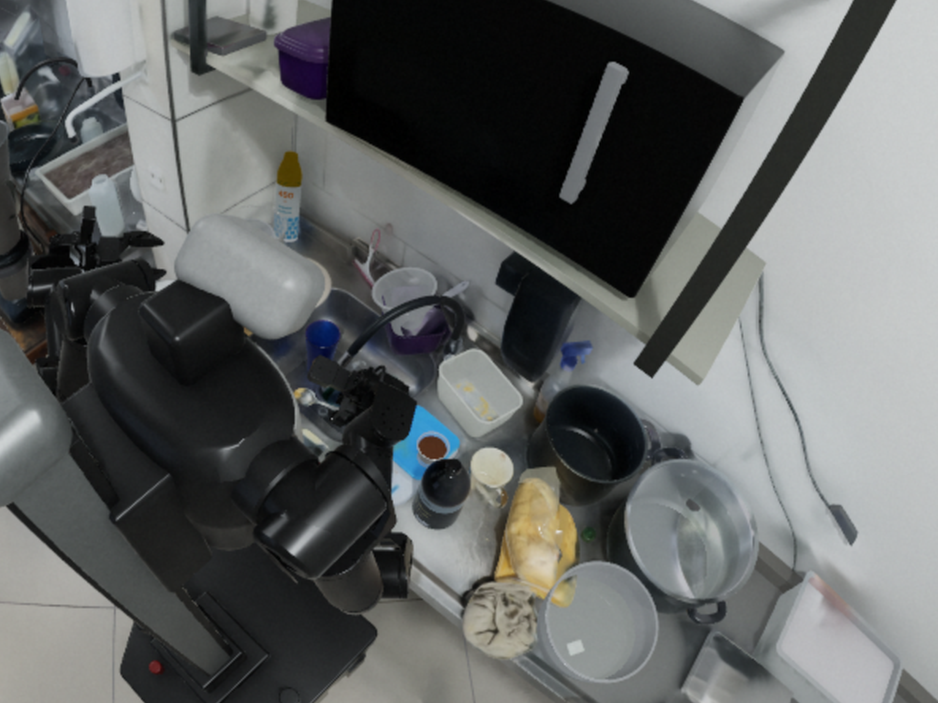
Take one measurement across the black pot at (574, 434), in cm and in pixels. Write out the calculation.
Physical size: about 21.5 cm
Edge pixels: (548, 404), (624, 481)
Size in pixels = sqrt((624 - 548)^2 + (481 - 404)^2) = 108 px
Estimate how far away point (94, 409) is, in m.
0.61
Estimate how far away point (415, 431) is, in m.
1.23
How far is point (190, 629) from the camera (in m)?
0.97
